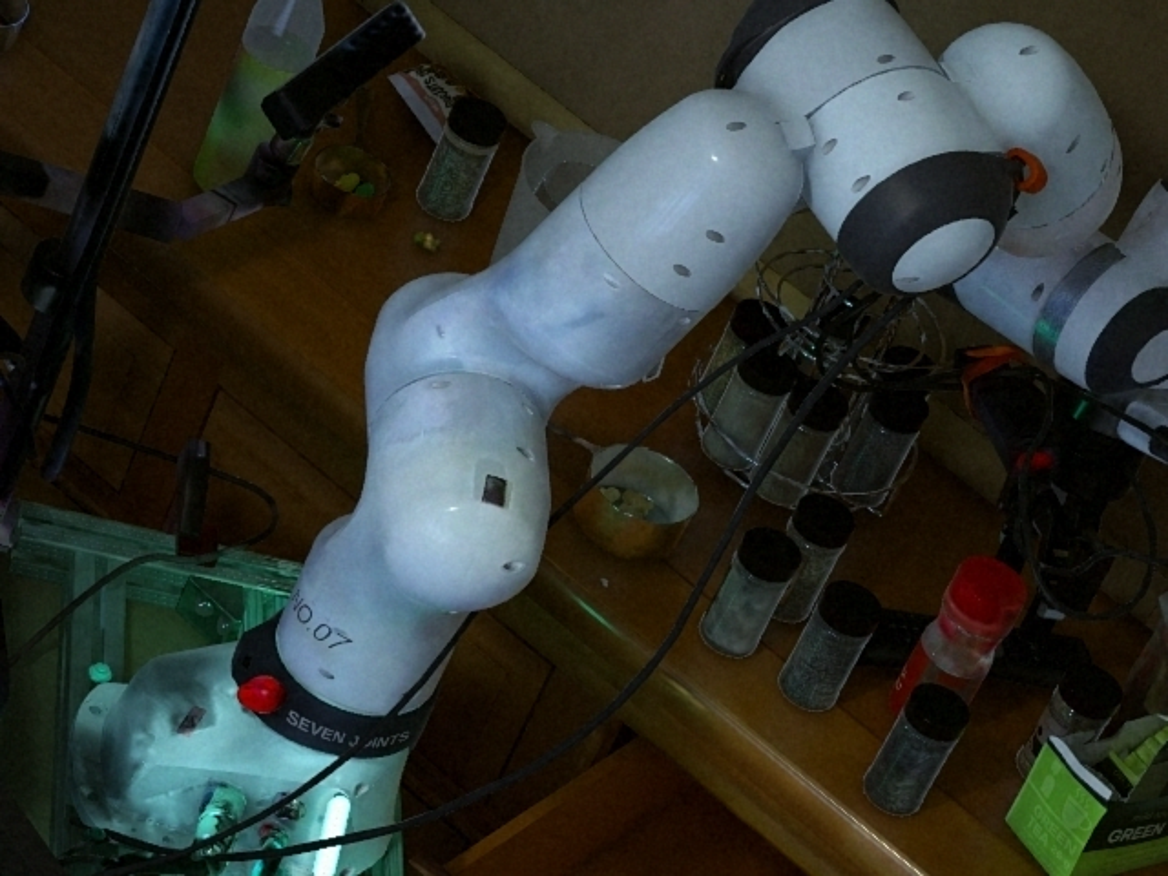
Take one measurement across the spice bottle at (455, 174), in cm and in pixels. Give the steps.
Real size ≈ 4.3 cm
Opposite edges: (429, 163), (479, 185)
Size in pixels = √((479 - 429)² + (185 - 163)²) = 55 px
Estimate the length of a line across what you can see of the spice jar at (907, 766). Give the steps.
Real size ≈ 4.2 cm
Opposite edges: (879, 751), (932, 780)
Size in pixels = √((932 - 879)² + (780 - 751)²) = 60 px
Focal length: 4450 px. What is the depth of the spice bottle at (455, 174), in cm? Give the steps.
Depth = focal length · real size / size in pixels = 4450 · 4.3 / 55 = 347.9 cm
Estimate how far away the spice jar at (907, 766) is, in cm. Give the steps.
Depth = focal length · real size / size in pixels = 4450 · 4.2 / 60 = 311.5 cm
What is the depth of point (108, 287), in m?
3.402
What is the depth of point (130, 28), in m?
3.483
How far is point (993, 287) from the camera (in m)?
3.014
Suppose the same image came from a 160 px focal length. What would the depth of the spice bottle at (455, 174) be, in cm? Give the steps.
Depth = focal length · real size / size in pixels = 160 · 4.3 / 55 = 12.5 cm
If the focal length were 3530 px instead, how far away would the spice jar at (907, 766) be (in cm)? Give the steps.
Depth = focal length · real size / size in pixels = 3530 · 4.2 / 60 = 247.1 cm
